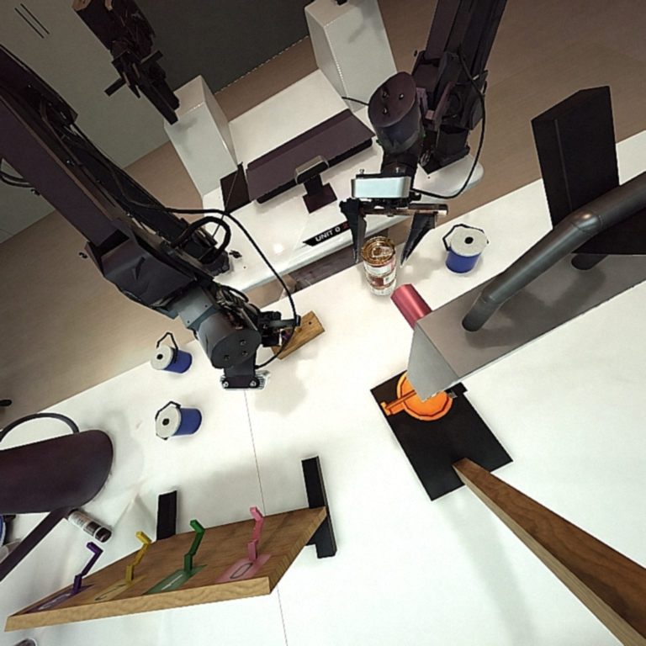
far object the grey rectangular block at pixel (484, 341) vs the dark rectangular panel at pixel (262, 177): The dark rectangular panel.
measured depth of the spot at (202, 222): 24.3 centimetres.
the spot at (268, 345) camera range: 37.9 centimetres.
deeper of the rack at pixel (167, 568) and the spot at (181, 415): The spot at (181, 415).
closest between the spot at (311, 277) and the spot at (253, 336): The spot at (253, 336).
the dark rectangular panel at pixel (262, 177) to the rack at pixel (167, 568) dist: 80.5 centimetres.
